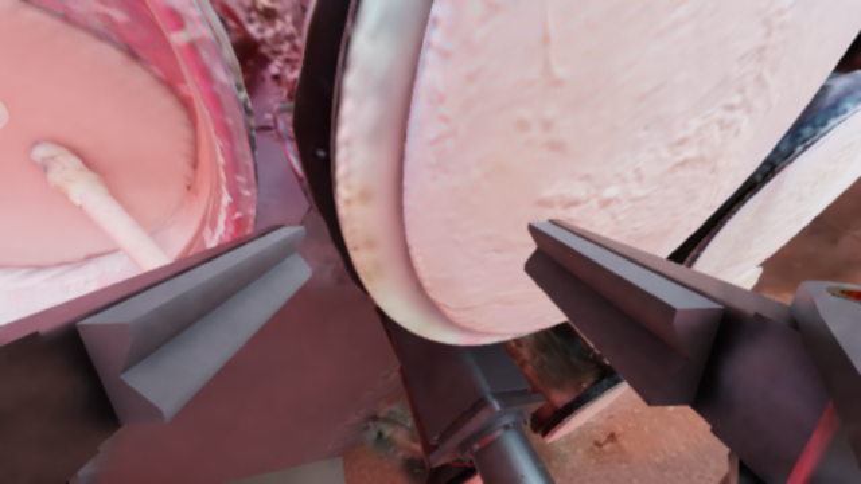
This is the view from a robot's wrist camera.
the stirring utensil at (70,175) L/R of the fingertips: left
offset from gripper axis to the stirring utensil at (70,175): left by 32.0 cm, up by 2.0 cm
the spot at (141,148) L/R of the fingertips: left
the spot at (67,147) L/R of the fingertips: left
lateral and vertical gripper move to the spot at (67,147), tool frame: left by 34.5 cm, up by 4.5 cm
